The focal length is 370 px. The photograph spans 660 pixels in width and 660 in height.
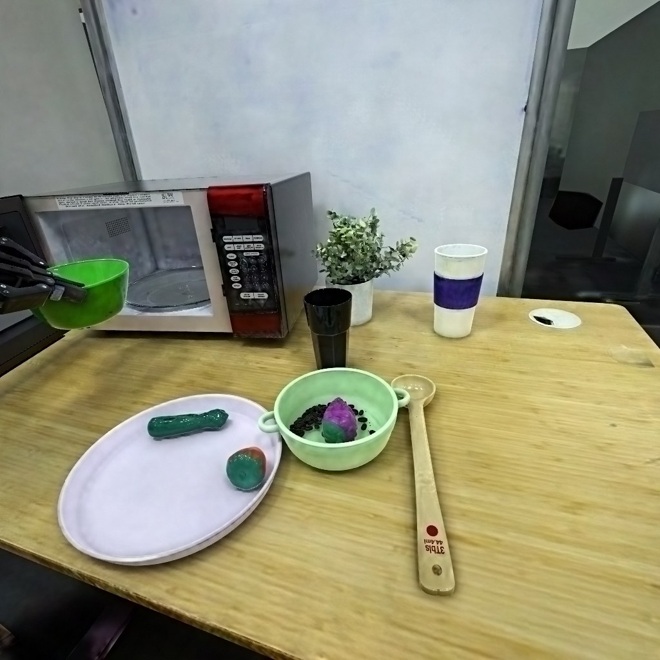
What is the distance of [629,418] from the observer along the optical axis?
0.490m

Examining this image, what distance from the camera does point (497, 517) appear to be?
37.9cm

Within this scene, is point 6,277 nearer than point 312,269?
Yes

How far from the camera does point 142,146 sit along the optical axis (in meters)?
1.035

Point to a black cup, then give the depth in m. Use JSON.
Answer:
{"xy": [334, 330], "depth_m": 0.573}

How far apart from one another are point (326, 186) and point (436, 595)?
85.3 centimetres

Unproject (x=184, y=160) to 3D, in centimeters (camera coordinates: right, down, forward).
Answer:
(-39.5, -46.1, 101.5)

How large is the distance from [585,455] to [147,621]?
1217 millimetres

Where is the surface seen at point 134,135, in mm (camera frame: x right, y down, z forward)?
(-538, -536, 1028)

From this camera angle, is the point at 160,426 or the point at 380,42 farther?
the point at 380,42

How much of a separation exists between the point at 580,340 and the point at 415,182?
48.3 cm

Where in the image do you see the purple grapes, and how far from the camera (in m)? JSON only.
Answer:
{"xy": [338, 427], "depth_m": 0.450}

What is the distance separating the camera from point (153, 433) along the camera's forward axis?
0.497m

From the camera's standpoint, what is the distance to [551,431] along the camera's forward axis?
479 millimetres

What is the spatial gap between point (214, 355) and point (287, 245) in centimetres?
24.7

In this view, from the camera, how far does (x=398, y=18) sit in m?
0.754

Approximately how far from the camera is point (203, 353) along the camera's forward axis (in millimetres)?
714

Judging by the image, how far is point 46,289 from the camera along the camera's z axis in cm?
45.6

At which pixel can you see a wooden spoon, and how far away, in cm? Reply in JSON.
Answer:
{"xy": [443, 577], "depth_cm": 32.2}

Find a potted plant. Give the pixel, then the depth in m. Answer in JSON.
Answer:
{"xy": [362, 283], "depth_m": 0.734}

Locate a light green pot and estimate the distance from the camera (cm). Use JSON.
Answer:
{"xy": [320, 385], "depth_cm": 54.1}

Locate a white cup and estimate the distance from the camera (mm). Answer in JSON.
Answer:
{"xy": [457, 262], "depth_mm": 630}

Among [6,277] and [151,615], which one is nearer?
[6,277]
